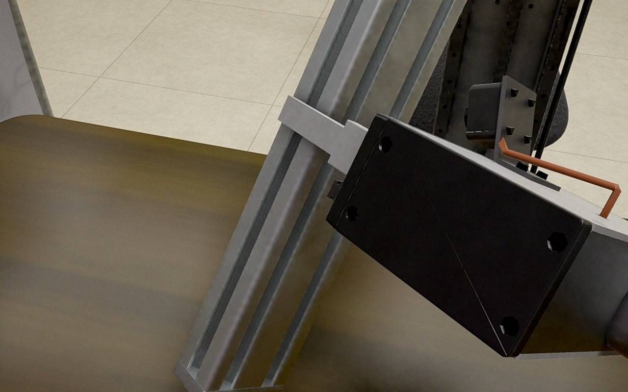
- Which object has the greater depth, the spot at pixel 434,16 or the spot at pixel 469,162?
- The spot at pixel 434,16
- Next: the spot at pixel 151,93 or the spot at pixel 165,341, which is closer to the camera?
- The spot at pixel 165,341
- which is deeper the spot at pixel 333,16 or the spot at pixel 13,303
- The spot at pixel 13,303
